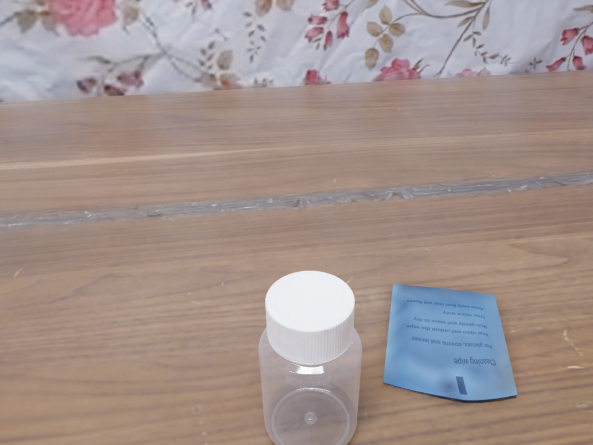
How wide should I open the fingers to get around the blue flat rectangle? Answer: 65 millimetres
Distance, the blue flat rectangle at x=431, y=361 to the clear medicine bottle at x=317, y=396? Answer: 96 millimetres
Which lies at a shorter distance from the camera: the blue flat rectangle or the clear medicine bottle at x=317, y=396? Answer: The clear medicine bottle
